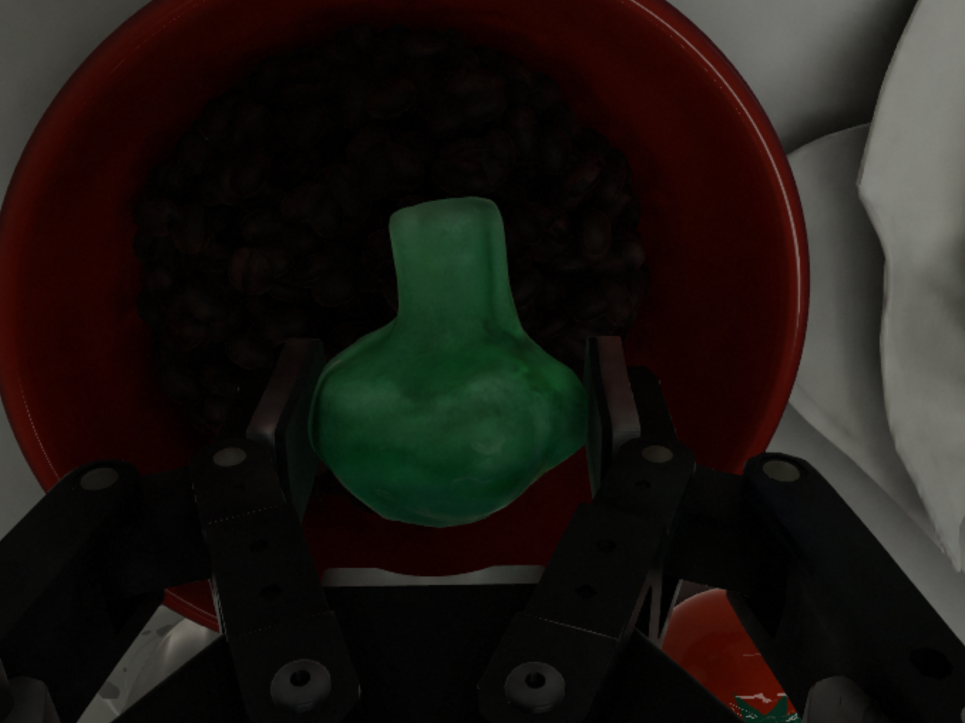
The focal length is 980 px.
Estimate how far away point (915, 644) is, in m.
0.119
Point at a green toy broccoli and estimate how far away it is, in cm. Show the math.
Pixel: (402, 412)
Edge pixels: (307, 428), (520, 326)
Size in the image = √((520 - 307)² + (428 - 326)²) = 236 px
Physical size ≈ 4.4 cm
Distance = focal length × physical size / size in the image = 980 × 4.4 / 236 = 18.3 cm
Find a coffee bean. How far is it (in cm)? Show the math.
Pixel: (599, 227)
Edge pixels: (594, 209), (594, 254)
Size in the image = 254 - 209 = 45 px
Physical size ≈ 1.1 cm
Distance = focal length × physical size / size in the image = 980 × 1.1 / 45 = 24.0 cm
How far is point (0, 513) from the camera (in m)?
0.263
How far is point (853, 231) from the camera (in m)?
0.256
